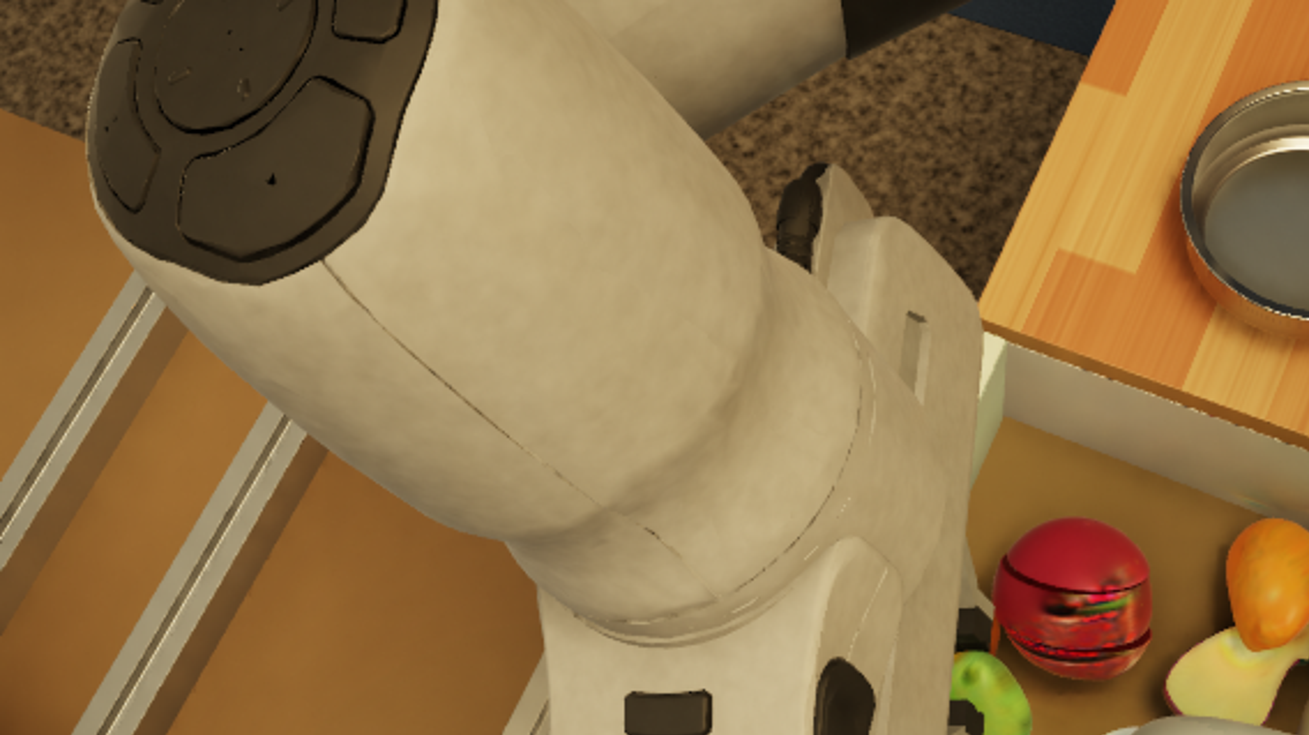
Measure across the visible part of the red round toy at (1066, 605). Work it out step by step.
Physical span ≈ 5.8 cm
Endpoints: (991, 594), (1149, 617)
Span in the image = √((1149 − 991)² + (617 − 594)²) = 160 px
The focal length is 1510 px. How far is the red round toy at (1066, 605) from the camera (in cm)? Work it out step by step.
Distance = focal length × physical span / span in the image = 1510 × 5.8 / 160 = 54.7 cm
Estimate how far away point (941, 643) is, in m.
0.392
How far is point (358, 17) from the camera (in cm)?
21.5
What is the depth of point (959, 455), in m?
0.416
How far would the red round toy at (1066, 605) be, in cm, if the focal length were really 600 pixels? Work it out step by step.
Distance = focal length × physical span / span in the image = 600 × 5.8 / 160 = 21.8 cm
